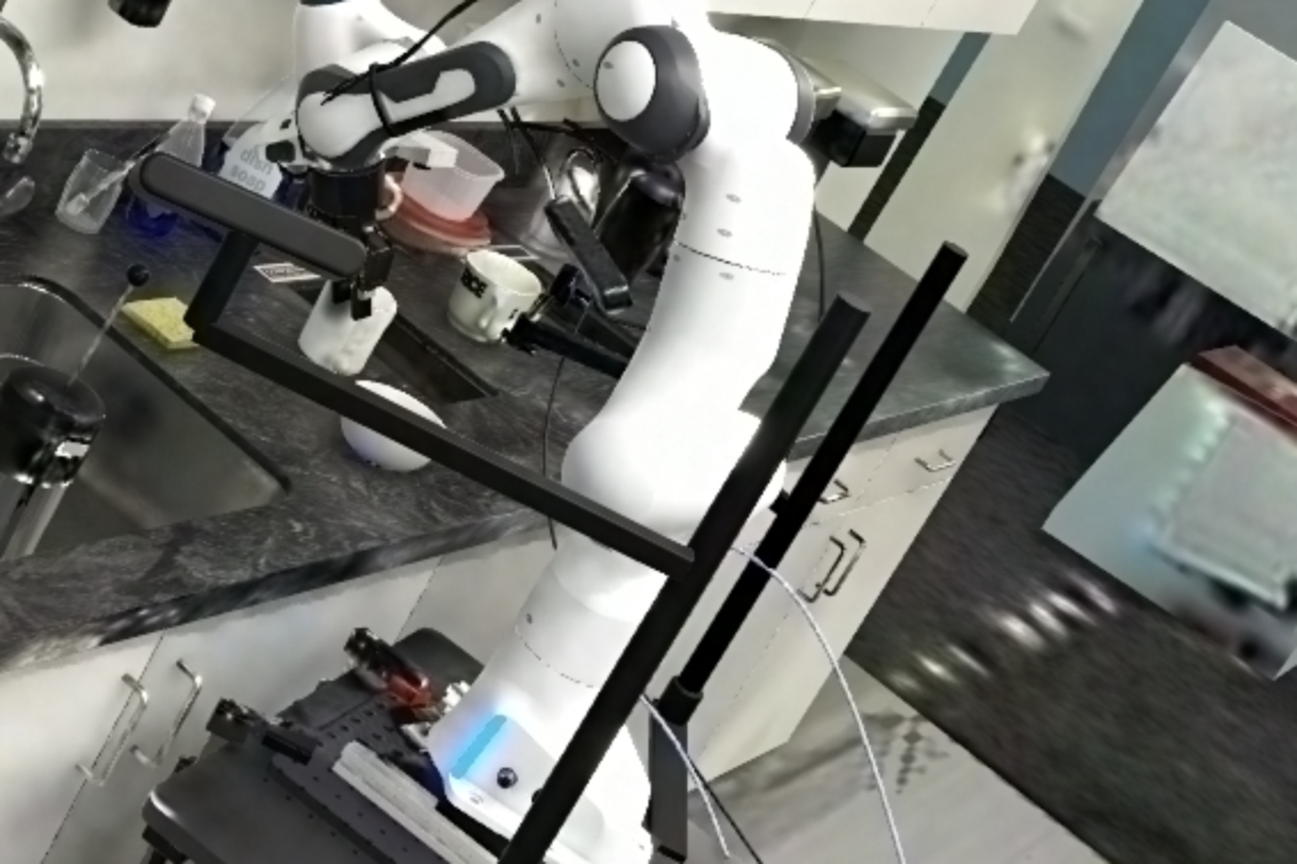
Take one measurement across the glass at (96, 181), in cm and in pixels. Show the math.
Actual size ~ 9.2 cm
Edges: (73, 228), (109, 155)
Size in the image = sqrt((109 - 73)**2 + (228 - 155)**2) = 81 px
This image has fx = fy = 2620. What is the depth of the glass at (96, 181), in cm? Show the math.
Depth = focal length * actual size / size in the image = 2620 * 9.2 / 81 = 297.6 cm
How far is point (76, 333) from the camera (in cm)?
272.9
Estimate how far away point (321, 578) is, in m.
2.484
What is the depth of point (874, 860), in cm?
426.4
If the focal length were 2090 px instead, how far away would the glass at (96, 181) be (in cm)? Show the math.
Depth = focal length * actual size / size in the image = 2090 * 9.2 / 81 = 237.4 cm
